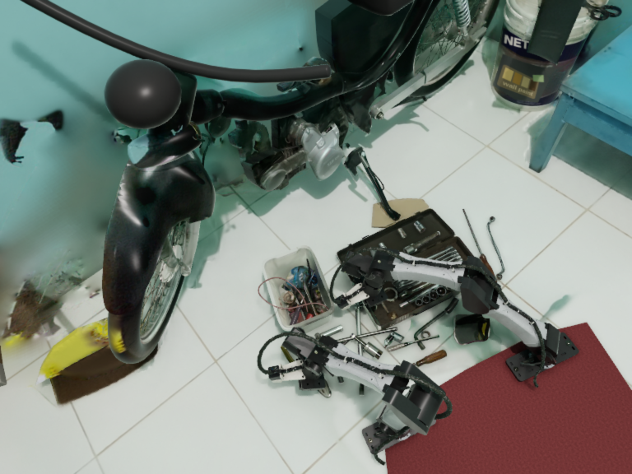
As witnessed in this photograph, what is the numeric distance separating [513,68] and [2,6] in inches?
65.33

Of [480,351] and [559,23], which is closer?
[480,351]

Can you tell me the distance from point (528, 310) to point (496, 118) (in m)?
0.857

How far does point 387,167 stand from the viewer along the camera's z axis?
1750 millimetres

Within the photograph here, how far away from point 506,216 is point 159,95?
4.026ft

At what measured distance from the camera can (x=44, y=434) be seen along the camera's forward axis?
1.352 m

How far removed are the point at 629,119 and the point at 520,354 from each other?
0.731 meters

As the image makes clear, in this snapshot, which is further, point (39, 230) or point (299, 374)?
point (39, 230)

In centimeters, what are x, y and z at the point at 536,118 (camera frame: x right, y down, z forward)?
(89.8, -48.0, 178.3)

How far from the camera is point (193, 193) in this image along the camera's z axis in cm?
105.5

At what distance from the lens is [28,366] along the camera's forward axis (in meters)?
1.486

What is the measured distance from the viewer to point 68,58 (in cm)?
115.4

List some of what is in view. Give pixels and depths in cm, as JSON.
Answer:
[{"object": "black motorcycle", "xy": [151, 199], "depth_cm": 101.4}]

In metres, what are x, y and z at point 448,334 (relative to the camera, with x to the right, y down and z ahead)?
(0.410, 0.301, 1.353)

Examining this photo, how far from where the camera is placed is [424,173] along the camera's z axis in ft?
5.607

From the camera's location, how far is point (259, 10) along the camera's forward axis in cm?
142.3

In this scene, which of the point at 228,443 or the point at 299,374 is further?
the point at 228,443

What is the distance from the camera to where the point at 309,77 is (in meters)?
0.849
